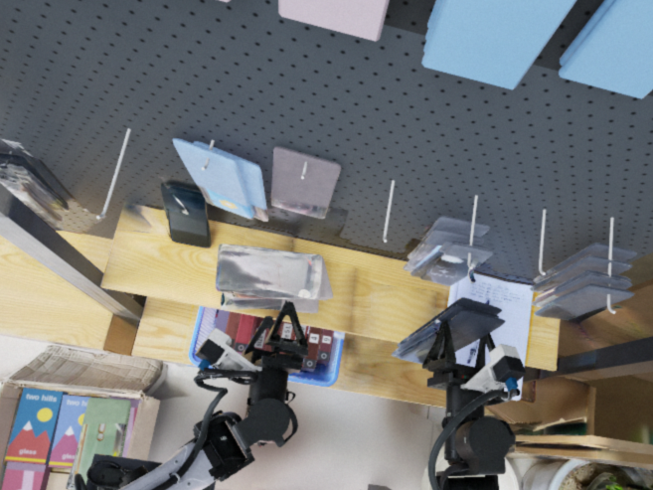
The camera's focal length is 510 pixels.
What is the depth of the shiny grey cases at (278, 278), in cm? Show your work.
True span ≈ 21.2 cm
Edge pixels: (215, 276), (328, 280)
Span in the image = sqrt((328 - 215)^2 + (280 - 276)^2) = 113 px
Depth = focal length * true span / span in the image = 510 * 21.2 / 113 = 95.7 cm
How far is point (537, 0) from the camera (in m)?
0.37
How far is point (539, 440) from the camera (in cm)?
111.9
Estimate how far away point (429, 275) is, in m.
0.90
